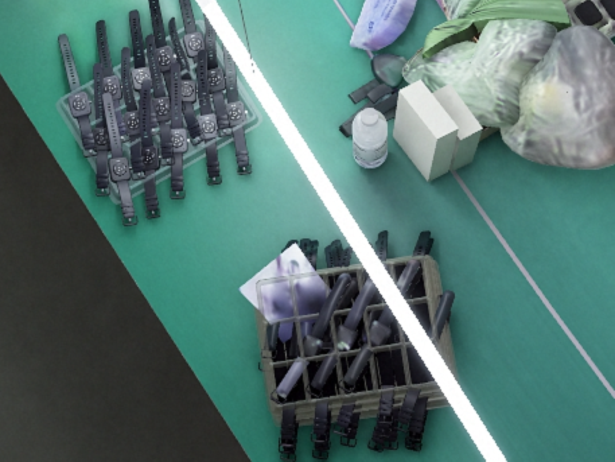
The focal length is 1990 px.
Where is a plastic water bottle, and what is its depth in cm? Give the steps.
Location: (373, 151)
Endpoints: (352, 139), (387, 139)
Size in pixels = 387 - 352 = 35 px
True size ≈ 5.9 cm
Distance = focal length * true size / size in pixels = 1990 * 5.9 / 35 = 335.5 cm
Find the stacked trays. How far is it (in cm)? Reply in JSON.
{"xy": [331, 346], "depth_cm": 333.4}
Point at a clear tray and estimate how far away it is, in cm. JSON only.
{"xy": [70, 120], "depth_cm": 358.7}
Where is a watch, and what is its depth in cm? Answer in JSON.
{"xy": [189, 86], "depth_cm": 358.5}
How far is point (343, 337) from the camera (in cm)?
333.3
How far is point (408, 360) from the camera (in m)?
3.32
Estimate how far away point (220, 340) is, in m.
3.46
